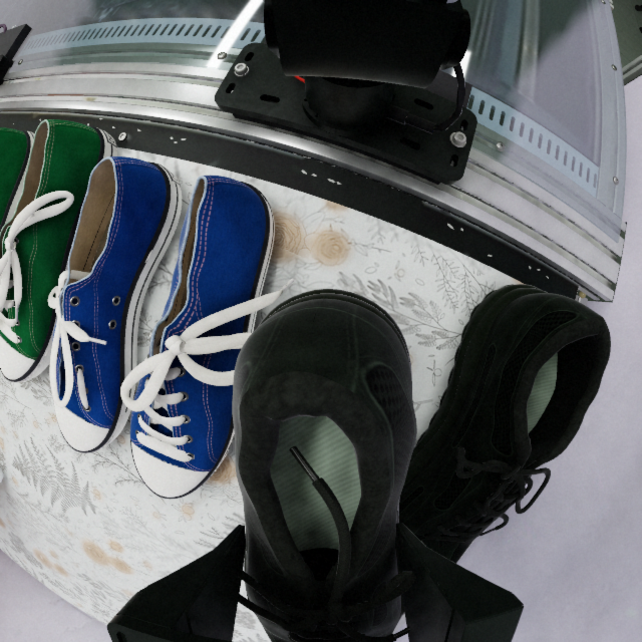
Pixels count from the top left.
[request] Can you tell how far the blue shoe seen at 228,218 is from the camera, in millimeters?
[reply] Approx. 183 millimetres.
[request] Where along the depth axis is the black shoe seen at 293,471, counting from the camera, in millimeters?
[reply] Approx. 138 millimetres.
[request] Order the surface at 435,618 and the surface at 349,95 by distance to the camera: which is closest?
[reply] The surface at 435,618.
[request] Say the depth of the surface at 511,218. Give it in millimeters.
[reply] Approx. 242 millimetres.
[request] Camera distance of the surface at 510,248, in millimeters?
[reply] Approx. 251 millimetres.
